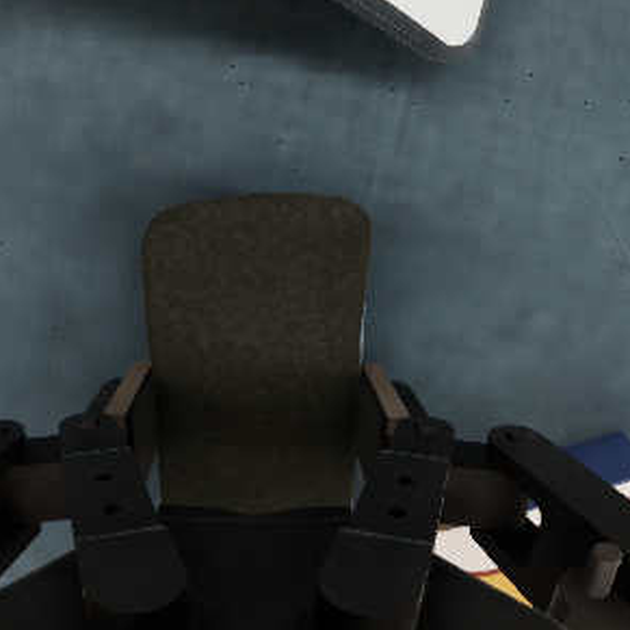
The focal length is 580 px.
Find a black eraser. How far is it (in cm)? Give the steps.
Pixel: (228, 267)
Opposite edges: (149, 353), (361, 353)
Apparent size = 361 − 149 = 212 px
Actual size ≈ 5.3 cm
Distance from the camera = focal length × actual size ÷ apparent size = 580 × 5.3 ÷ 212 = 14.5 cm
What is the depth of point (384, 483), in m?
0.08
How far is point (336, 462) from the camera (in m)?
0.15
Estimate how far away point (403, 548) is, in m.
0.06
